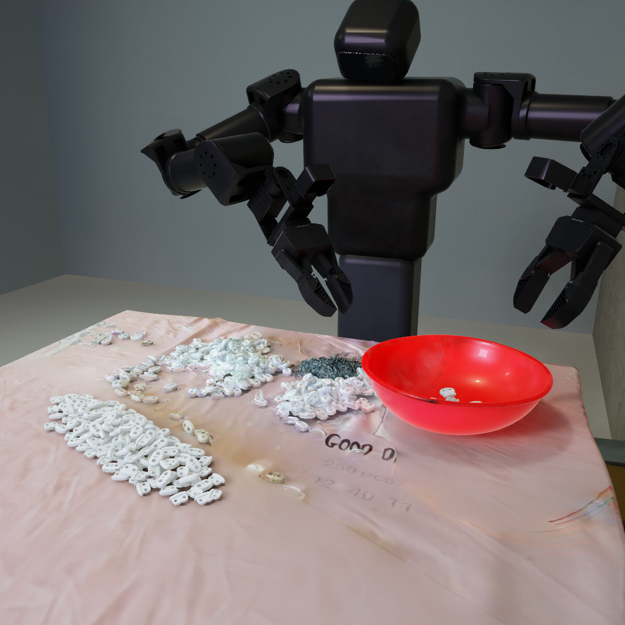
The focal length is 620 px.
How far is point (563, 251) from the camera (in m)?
0.84
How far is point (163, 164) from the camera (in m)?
1.17
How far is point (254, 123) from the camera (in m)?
1.33
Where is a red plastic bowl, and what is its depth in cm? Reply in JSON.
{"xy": [511, 394], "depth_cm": 89.3}
